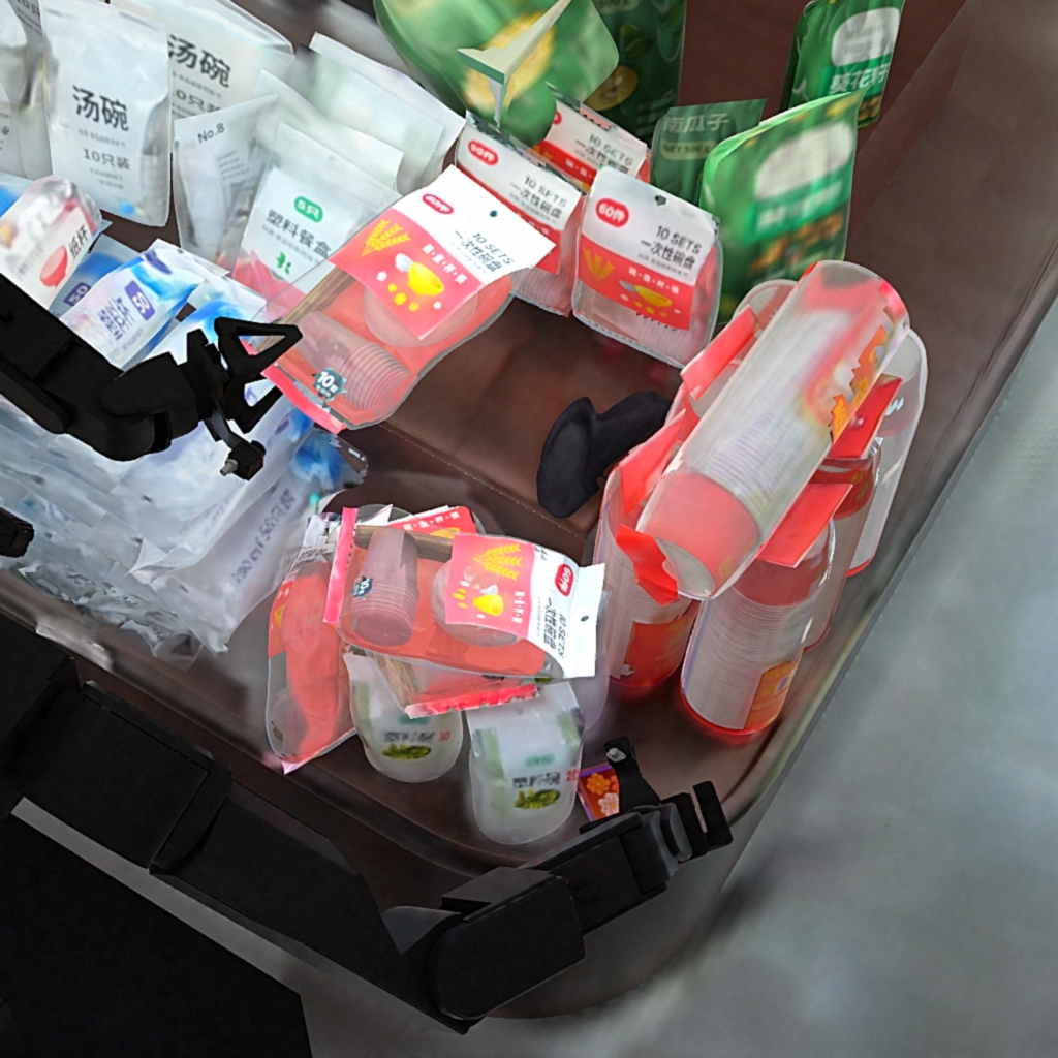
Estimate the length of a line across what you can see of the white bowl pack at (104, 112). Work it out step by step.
Actual span ≈ 13.5 cm
Edges: (46, 116), (171, 109)
Apparent span = √((171 − 46)² + (116 − 109)²) = 125 px
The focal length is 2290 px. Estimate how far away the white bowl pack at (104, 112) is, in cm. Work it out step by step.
Depth = focal length × actual span / apparent span = 2290 × 13.5 / 125 = 247.3 cm
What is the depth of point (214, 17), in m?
2.415
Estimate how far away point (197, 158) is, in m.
2.361
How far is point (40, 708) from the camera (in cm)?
179.1
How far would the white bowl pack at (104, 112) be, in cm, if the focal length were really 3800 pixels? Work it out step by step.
Depth = focal length × actual span / apparent span = 3800 × 13.5 / 125 = 410.4 cm
